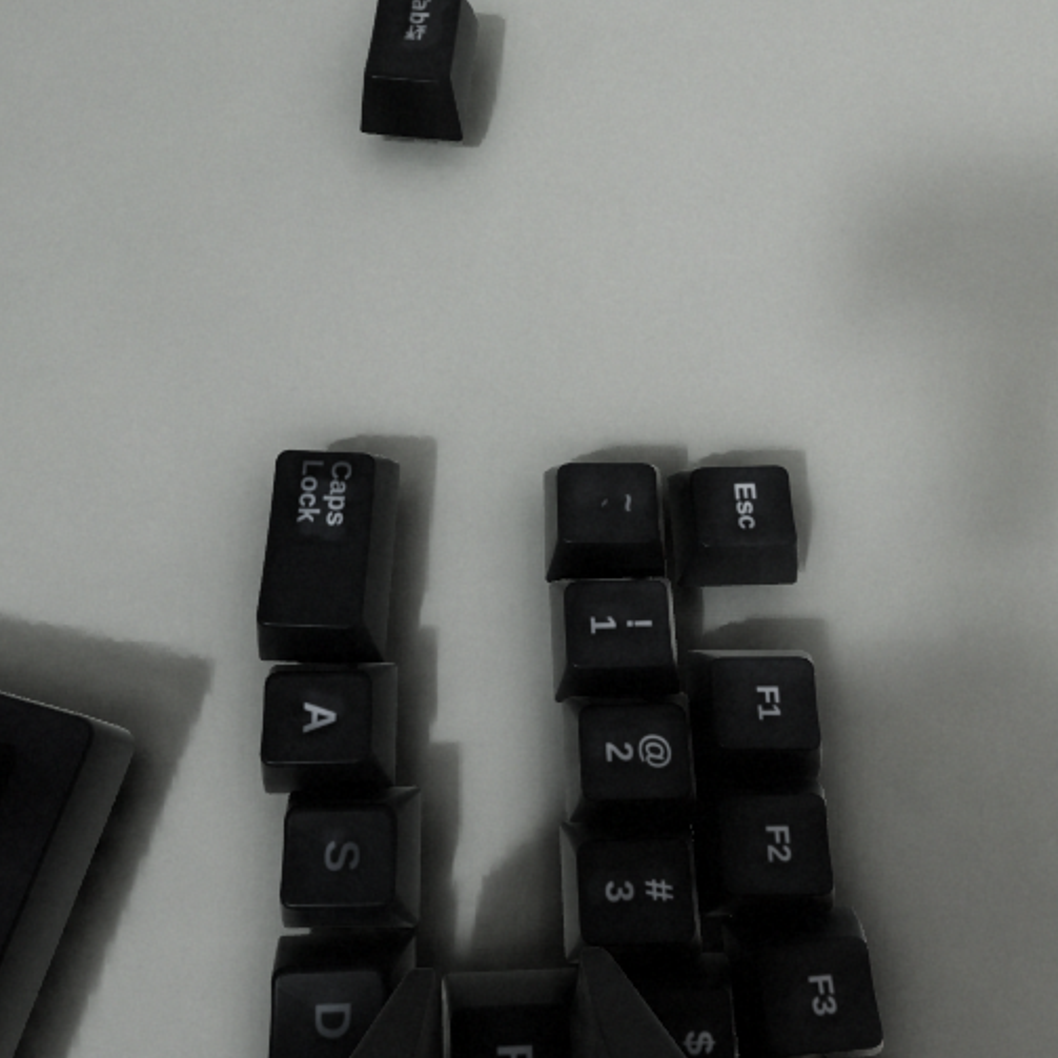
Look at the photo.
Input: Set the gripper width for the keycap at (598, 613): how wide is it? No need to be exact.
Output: about 2cm
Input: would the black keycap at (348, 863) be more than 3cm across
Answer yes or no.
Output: no
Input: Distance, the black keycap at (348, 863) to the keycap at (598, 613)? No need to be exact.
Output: about 5cm
